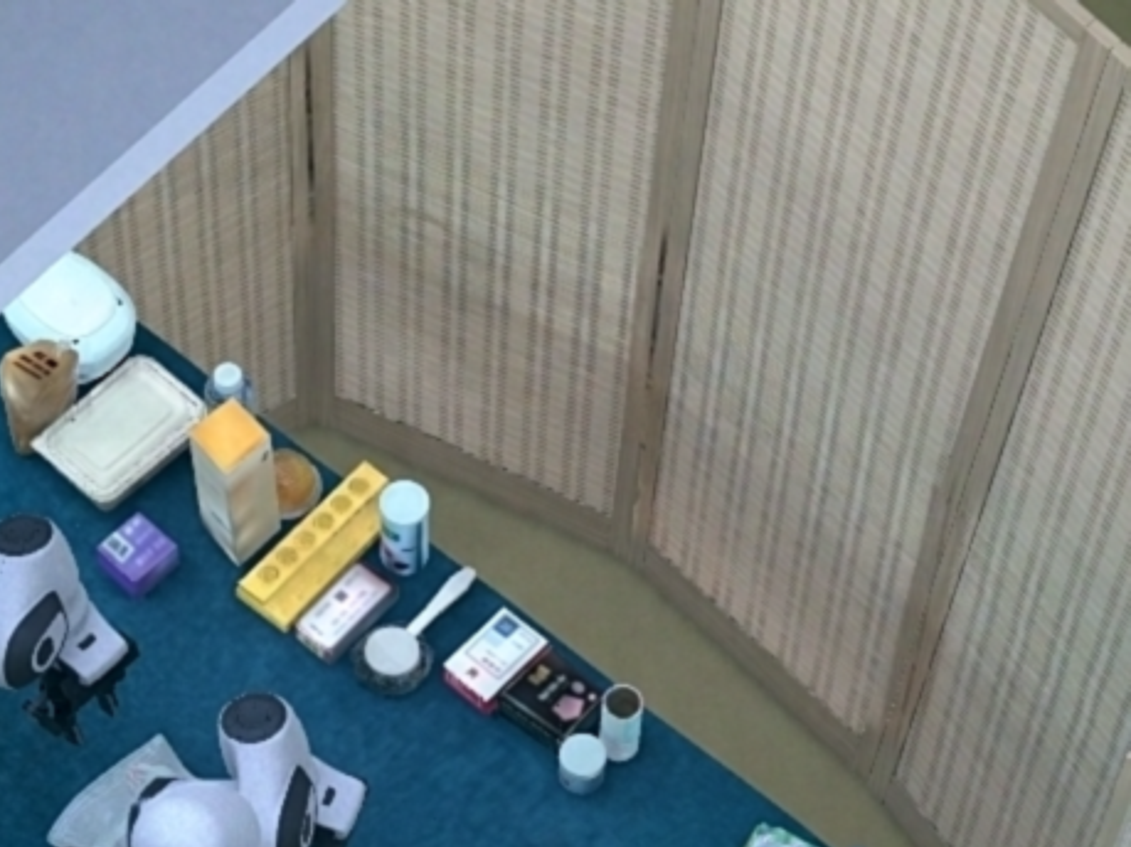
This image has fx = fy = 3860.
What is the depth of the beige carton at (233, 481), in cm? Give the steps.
Physical size ≈ 9.3 cm
Edges: (197, 487), (275, 475)
Size in the image = sqrt((275 - 197)^2 + (487 - 475)^2) = 79 px
Depth = focal length * physical size / size in the image = 3860 * 9.3 / 79 = 454.4 cm
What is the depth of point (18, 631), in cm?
402.0
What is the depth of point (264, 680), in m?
4.45
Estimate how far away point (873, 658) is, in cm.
493.8
